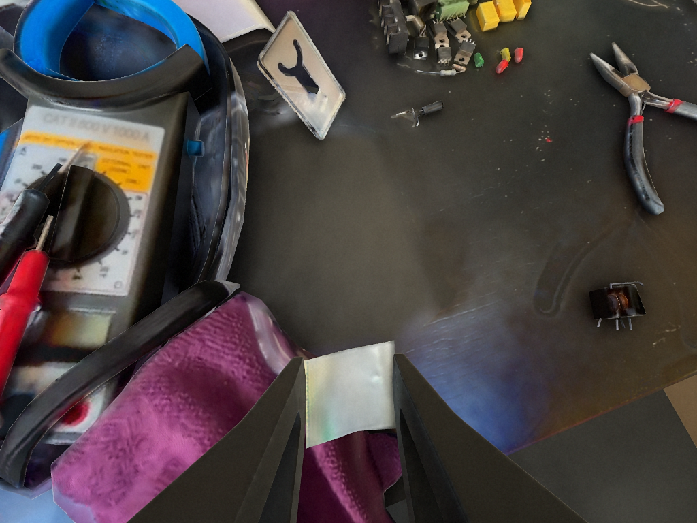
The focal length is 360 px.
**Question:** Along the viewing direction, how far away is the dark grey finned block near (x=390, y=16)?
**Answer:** 24.1 centimetres

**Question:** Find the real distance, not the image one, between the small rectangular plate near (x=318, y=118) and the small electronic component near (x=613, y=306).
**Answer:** 20.1 centimetres

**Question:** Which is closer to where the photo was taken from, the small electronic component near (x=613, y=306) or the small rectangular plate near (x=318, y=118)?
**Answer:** The small electronic component

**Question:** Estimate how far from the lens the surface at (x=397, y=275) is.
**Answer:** 21.2 centimetres

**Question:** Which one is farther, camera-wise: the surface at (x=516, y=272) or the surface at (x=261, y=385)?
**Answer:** The surface at (x=516, y=272)

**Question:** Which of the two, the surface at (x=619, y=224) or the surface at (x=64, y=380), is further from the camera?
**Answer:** The surface at (x=619, y=224)

